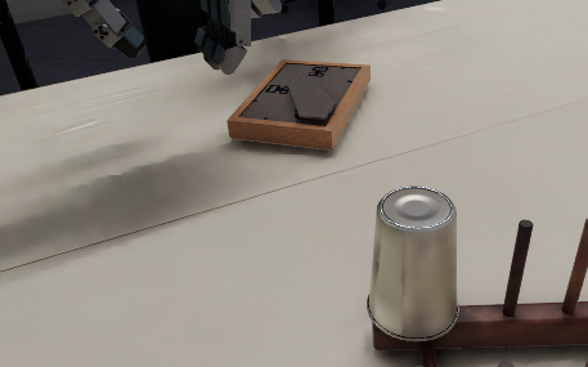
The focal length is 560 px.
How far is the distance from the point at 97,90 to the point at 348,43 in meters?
0.372

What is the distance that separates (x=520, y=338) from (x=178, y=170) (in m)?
0.370

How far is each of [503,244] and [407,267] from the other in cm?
16.8

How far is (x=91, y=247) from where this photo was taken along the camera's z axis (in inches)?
19.57

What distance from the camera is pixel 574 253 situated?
442 mm

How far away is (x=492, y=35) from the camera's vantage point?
32.46 inches

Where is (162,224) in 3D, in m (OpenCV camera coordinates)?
(-0.121, 0.038, 0.516)

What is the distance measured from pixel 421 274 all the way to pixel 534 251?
0.168 meters

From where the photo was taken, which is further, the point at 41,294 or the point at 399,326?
the point at 41,294

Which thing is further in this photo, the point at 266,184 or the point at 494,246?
the point at 266,184

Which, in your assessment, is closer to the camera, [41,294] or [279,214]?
[41,294]

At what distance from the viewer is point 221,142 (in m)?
0.631

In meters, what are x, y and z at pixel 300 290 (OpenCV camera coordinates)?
(0.005, 0.083, 0.434)

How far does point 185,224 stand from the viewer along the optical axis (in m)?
0.513

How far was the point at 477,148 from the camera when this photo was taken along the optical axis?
57.7cm

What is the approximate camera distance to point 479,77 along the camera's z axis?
2.335 feet

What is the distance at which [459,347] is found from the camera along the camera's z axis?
1.222 ft
